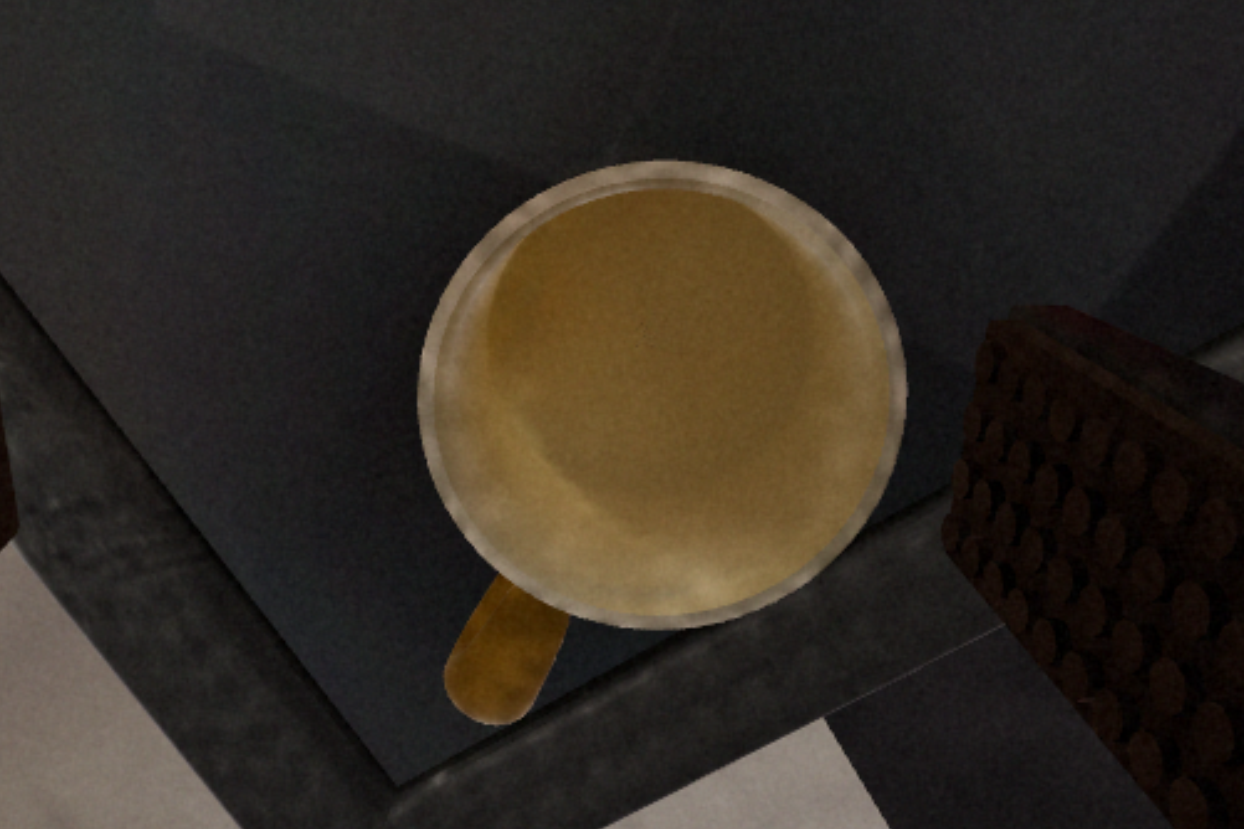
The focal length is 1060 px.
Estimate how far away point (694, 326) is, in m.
0.27
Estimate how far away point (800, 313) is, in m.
0.26
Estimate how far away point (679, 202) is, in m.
0.26
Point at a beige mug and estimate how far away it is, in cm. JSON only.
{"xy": [649, 304], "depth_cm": 27.0}
